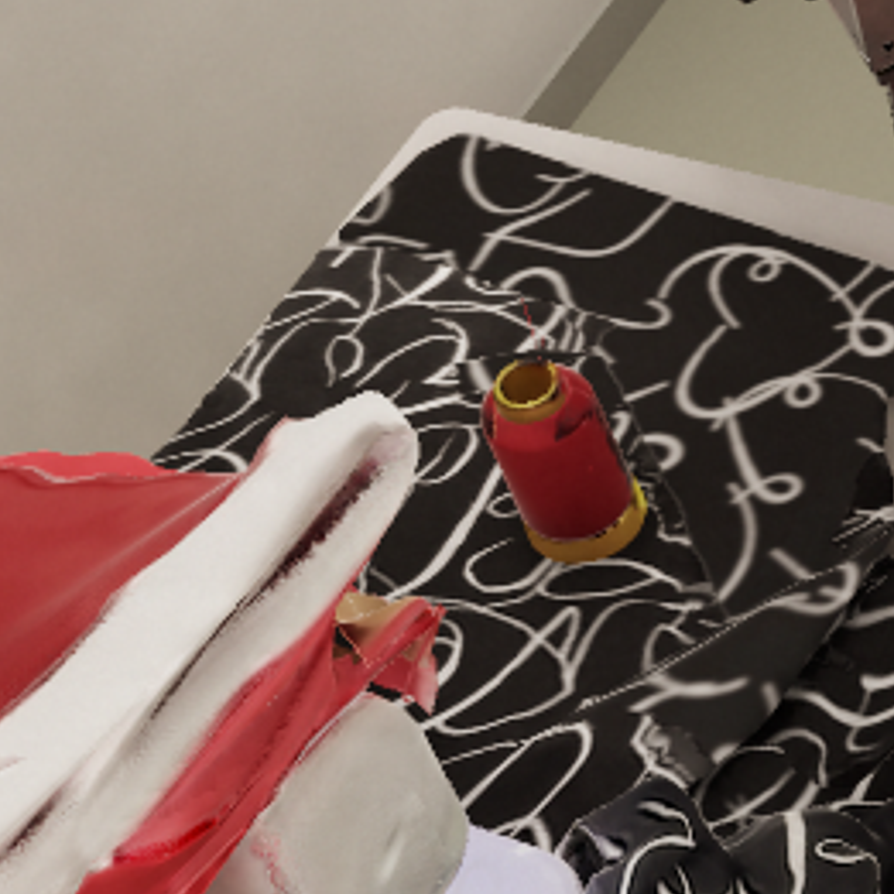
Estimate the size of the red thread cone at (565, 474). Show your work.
Actual size: about 10.8 cm
Edges: (513, 363), (605, 558)
Apparent size = sqrt((605 - 513)^2 + (558 - 363)^2) = 216 px
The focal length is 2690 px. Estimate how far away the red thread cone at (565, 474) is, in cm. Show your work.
Depth = focal length * actual size / apparent size = 2690 * 10.8 / 216 = 134.5 cm
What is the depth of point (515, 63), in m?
2.650
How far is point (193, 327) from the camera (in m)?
2.316
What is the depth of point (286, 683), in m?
0.898
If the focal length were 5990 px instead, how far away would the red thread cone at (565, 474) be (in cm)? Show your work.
Depth = focal length * actual size / apparent size = 5990 * 10.8 / 216 = 299.5 cm
